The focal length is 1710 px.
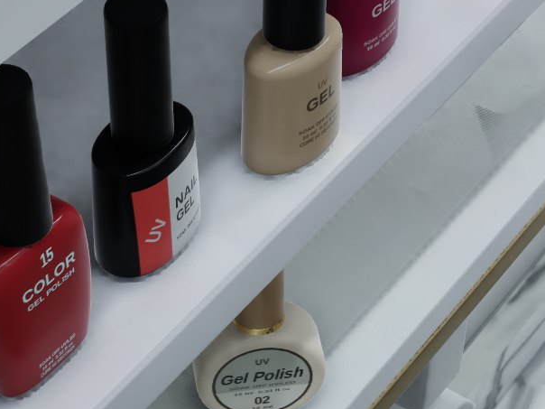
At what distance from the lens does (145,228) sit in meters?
0.427

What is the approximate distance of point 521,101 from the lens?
69.5 cm

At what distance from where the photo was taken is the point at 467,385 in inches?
40.32

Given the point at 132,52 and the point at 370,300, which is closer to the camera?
the point at 132,52

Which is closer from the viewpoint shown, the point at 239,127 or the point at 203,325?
the point at 203,325

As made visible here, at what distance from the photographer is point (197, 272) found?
1.451ft

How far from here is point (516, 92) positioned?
699 millimetres

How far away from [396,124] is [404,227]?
0.149 m

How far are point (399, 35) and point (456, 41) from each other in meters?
0.017

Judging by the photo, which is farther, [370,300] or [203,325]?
[370,300]

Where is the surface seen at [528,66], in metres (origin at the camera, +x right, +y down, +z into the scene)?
(0.107, -0.058, 0.712)

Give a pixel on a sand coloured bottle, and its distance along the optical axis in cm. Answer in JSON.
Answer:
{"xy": [285, 92], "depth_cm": 44.8}

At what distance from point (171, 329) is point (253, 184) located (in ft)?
0.186

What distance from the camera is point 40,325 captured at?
1.307 feet

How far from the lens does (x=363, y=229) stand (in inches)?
25.21

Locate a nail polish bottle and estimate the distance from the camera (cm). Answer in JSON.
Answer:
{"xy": [163, 218], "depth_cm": 43.0}

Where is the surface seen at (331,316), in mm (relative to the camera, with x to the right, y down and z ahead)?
(21, 40, 608)

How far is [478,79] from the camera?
70.5cm

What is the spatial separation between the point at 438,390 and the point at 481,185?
8.76 inches
